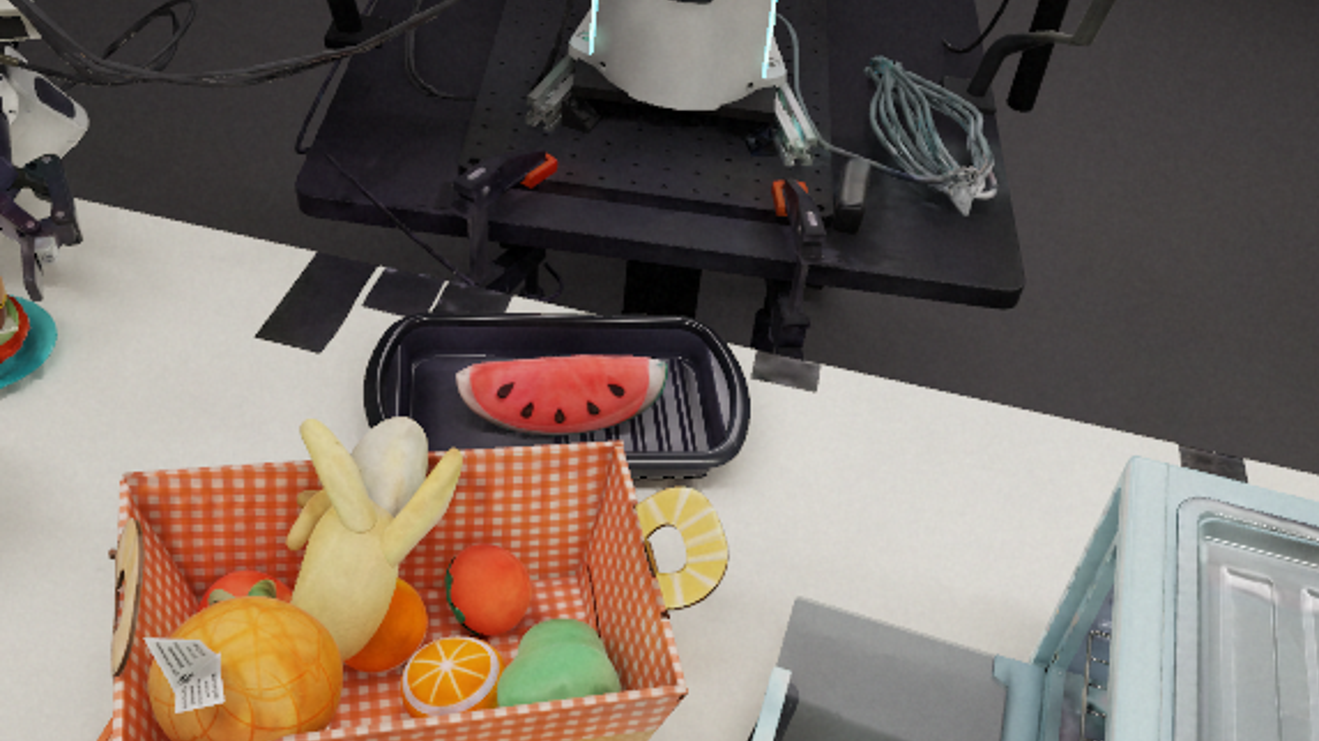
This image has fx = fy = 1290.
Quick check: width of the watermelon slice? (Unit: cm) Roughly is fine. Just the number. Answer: 5
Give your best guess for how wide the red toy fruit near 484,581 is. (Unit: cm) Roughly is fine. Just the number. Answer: 5
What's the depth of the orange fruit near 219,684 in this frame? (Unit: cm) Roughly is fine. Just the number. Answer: 55
